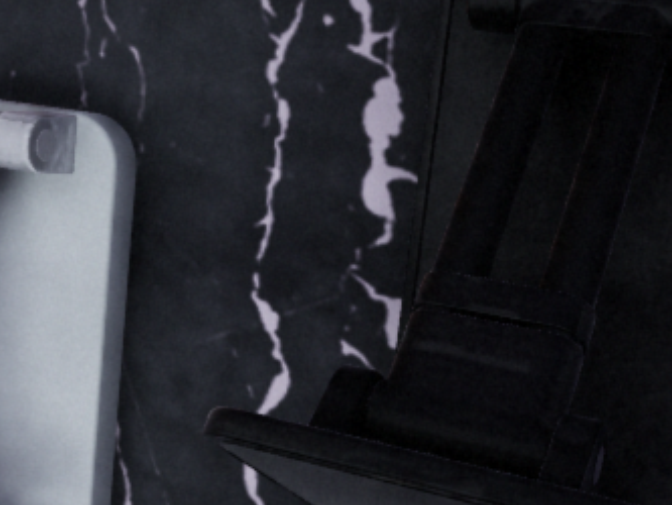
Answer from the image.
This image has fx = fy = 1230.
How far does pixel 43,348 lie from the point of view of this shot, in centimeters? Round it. 29 cm
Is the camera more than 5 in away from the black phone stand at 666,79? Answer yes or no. Yes
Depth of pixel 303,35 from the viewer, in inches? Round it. 11 in
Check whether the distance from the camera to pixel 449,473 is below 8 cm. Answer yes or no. No
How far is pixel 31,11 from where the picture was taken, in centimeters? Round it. 29 cm
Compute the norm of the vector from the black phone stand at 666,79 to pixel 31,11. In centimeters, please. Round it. 15 cm
